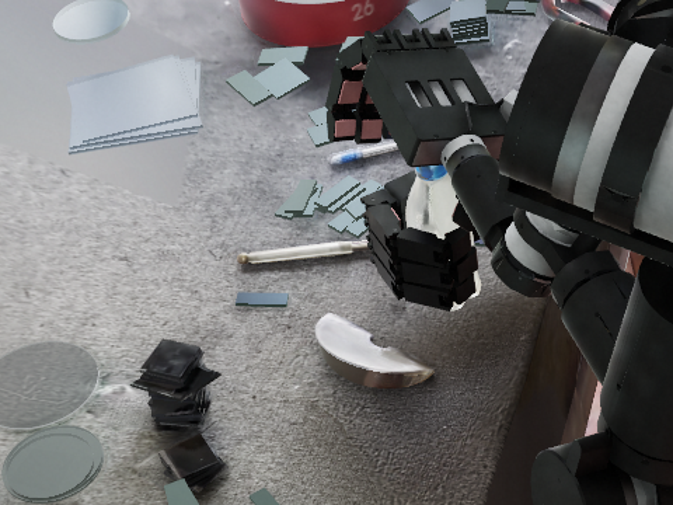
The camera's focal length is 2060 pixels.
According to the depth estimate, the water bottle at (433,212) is 2.24m from the camera.
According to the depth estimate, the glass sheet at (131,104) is 2.81m from the camera.
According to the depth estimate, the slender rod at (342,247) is 2.52m from the camera.
